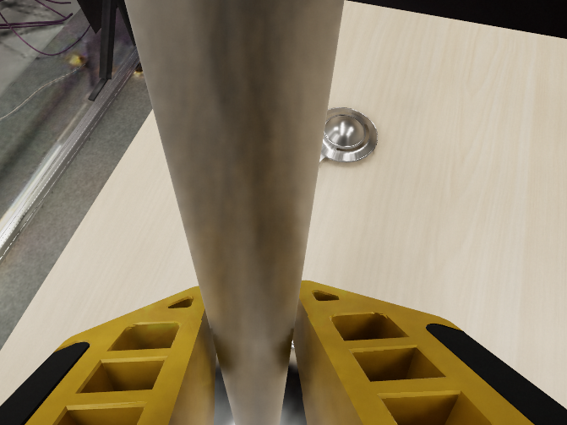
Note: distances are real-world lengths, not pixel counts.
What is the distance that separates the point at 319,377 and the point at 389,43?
48.8cm

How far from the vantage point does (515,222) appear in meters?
0.357

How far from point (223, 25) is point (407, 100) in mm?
441

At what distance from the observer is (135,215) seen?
1.114 feet

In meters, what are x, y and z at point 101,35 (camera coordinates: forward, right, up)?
(1.236, -0.691, 0.671)

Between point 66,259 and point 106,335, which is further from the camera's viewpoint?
point 66,259

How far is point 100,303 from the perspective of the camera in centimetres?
29.8

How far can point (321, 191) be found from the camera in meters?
0.363

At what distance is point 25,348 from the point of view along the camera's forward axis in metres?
0.277

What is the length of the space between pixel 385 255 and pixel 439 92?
0.724 feet

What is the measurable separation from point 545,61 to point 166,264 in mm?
501

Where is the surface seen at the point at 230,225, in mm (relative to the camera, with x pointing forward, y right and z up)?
(38, -6, -1)

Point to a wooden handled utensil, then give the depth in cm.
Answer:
(339, 128), 37.0 cm

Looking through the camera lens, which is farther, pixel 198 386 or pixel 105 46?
pixel 105 46

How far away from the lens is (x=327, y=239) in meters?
0.339

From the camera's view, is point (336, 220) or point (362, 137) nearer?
point (336, 220)

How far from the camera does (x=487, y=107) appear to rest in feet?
1.382

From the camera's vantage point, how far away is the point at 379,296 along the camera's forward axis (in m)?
0.317
